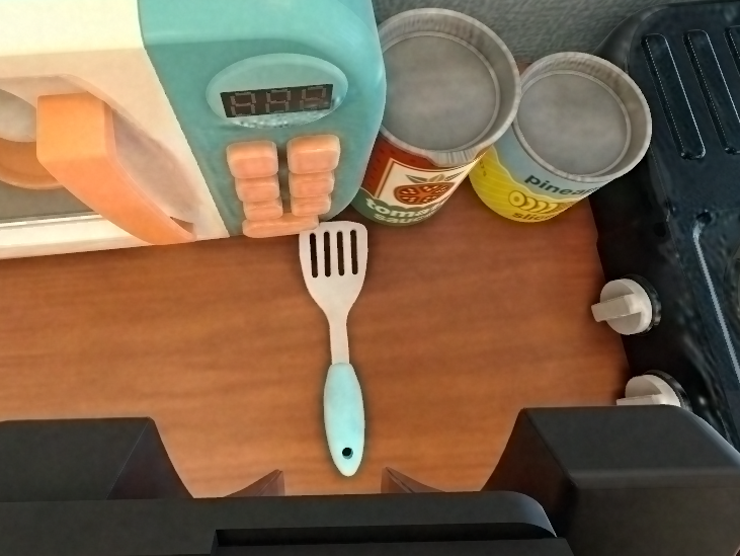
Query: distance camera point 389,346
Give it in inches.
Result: approximately 9.3 inches
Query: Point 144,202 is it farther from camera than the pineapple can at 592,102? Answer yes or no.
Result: no
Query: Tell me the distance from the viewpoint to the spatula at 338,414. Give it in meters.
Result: approximately 0.217 meters
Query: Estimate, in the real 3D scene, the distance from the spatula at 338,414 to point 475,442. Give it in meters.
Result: approximately 0.072 meters
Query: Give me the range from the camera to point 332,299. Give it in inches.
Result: approximately 9.3 inches
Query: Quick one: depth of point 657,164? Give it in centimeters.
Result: approximately 23.2 centimeters
